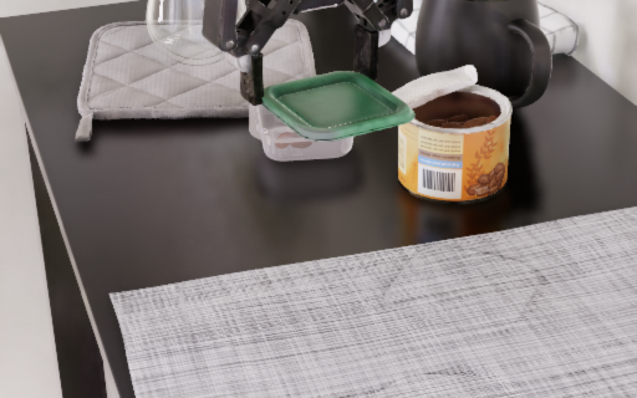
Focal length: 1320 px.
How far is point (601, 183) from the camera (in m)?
1.01
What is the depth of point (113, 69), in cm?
118.5
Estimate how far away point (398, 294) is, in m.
0.88
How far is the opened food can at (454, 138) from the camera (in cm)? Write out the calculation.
Real size ≈ 10.7 cm
Endpoints: (450, 70), (458, 203)
Size in the image = √((458 − 450)² + (203 − 70)²) = 133 px
Distance = focal length × real size ÷ size in the image = 1320 × 10.7 ÷ 133 = 106.2 cm
